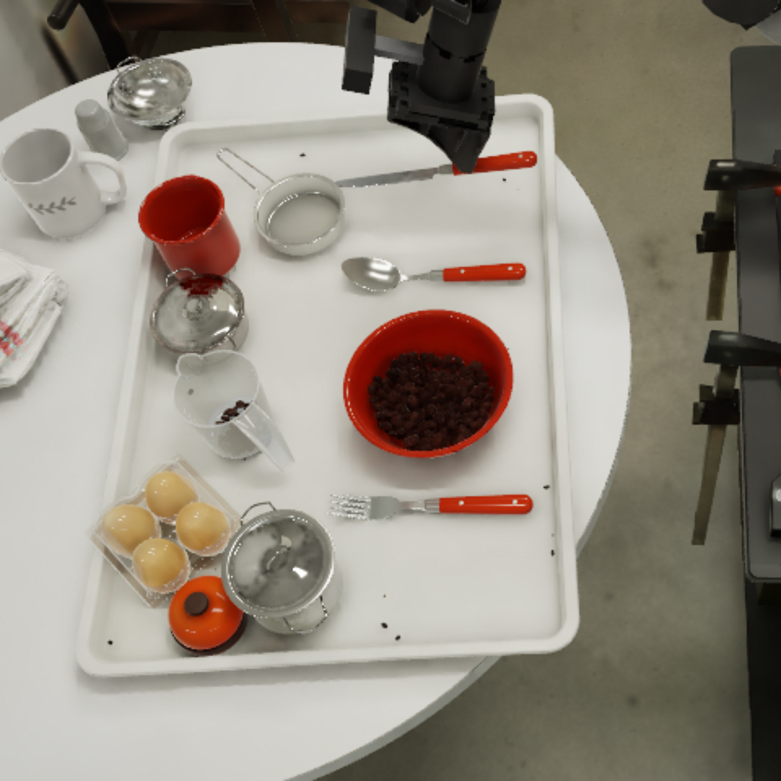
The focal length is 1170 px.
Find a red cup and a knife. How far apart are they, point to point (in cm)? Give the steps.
Red cup: at (204, 235), depth: about 119.6 cm
Knife: at (415, 176), depth: about 120.8 cm
Difference in the image plane: about 22.3 cm
Depth difference = 120.8 - 119.6 = 1.2 cm
Total distance = sqrt(difference in the image plane^2 + depth difference^2) = sqrt(22.3^2 + 1.2^2) = 22.3 cm
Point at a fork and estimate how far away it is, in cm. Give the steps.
Location: (518, 503)
Edge pixels: (330, 507), (532, 507)
Size in pixels = 532 - 330 = 202 px
True size: about 19.0 cm
Distance = focal length * true size / size in pixels = 1170 * 19.0 / 202 = 110.0 cm
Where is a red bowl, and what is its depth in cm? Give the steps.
Location: (454, 331)
Edge pixels: (343, 383), (512, 383)
Size in pixels = 512 - 343 = 169 px
True size: about 16.1 cm
Distance = focal length * true size / size in pixels = 1170 * 16.1 / 169 = 111.5 cm
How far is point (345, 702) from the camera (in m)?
1.026
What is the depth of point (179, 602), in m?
1.040
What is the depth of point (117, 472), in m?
1.127
